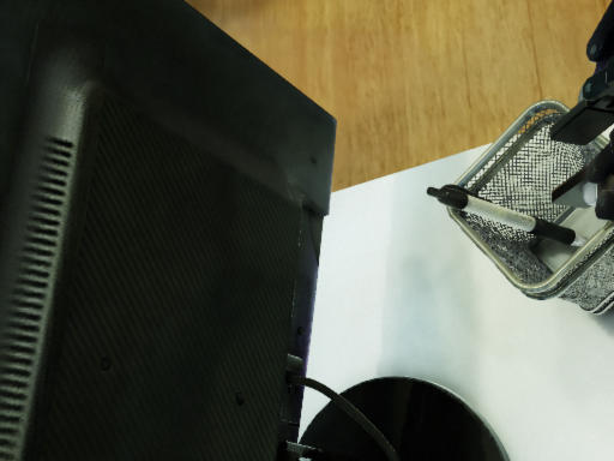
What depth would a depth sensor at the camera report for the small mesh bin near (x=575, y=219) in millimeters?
598
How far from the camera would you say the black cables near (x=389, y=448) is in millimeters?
577
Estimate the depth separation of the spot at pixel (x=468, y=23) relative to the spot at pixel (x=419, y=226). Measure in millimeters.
975
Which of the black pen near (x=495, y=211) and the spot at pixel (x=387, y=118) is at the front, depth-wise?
black pen near (x=495, y=211)
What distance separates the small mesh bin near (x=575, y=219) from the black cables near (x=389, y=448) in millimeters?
210
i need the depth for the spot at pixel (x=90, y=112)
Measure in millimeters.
407
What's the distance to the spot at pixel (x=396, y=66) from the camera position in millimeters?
1747
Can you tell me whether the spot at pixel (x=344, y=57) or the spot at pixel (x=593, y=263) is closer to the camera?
spot at pixel (x=593, y=263)
